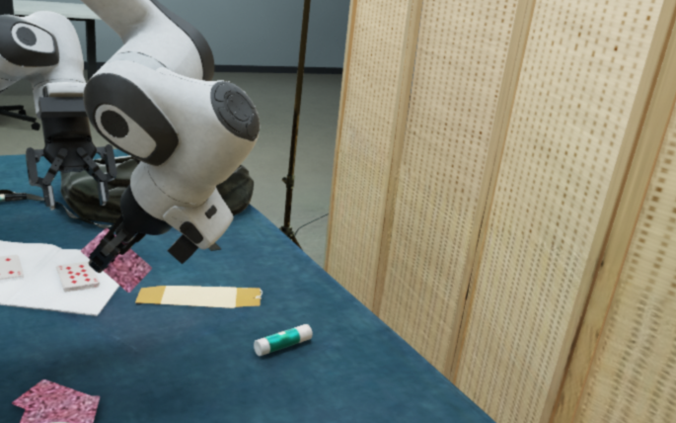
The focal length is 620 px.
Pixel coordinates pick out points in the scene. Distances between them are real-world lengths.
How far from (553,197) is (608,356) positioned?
315 mm

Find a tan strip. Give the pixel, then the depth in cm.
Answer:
(187, 293), 110.8 cm

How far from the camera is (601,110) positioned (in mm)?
1052

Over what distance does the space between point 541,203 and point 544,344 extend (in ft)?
0.923

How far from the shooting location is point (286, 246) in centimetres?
134.0

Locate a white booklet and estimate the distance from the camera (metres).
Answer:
(43, 287), 1.072 metres

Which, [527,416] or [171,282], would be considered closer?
[171,282]

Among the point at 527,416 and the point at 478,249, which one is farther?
the point at 478,249

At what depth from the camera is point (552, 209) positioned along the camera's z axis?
1.199 meters

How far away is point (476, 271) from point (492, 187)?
22.7 centimetres

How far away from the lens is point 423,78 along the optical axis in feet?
5.898

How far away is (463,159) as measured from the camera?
5.327 ft

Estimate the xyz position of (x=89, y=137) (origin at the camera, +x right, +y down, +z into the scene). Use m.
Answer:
(-0.434, -0.128, 1.085)

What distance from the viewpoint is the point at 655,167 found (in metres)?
0.946

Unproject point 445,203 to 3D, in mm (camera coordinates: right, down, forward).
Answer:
(301, -23, 1717)

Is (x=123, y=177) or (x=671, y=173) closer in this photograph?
(x=671, y=173)

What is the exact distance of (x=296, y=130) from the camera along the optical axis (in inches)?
85.91

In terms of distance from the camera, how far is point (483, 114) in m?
1.533

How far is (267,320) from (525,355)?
1.876ft
